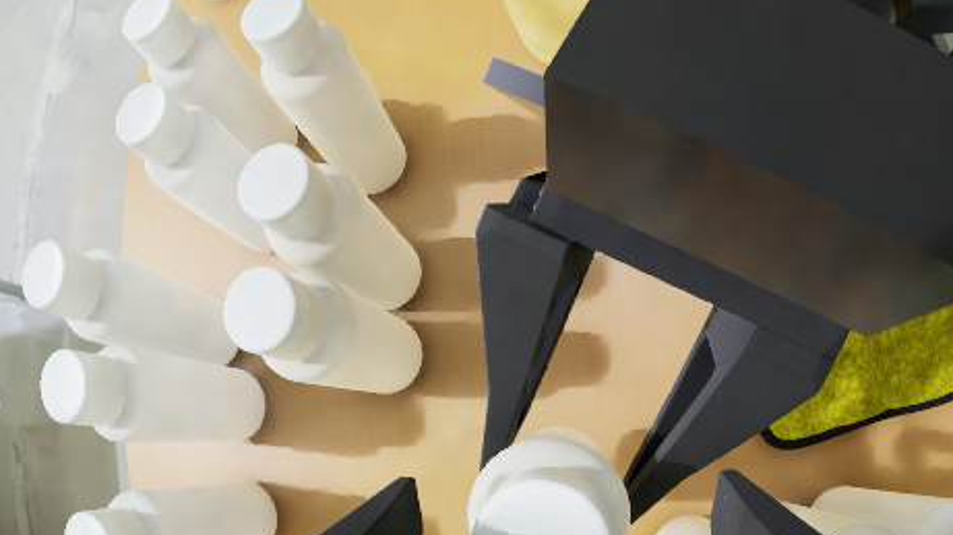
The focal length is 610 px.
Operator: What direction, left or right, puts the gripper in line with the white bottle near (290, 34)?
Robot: Left
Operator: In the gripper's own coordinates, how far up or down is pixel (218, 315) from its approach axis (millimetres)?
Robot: 42 mm down
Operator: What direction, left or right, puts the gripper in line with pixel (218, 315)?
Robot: Left
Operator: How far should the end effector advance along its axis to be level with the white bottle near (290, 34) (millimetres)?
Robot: Around 116 mm
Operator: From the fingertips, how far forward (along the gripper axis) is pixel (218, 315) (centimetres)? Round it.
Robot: Around 15 cm
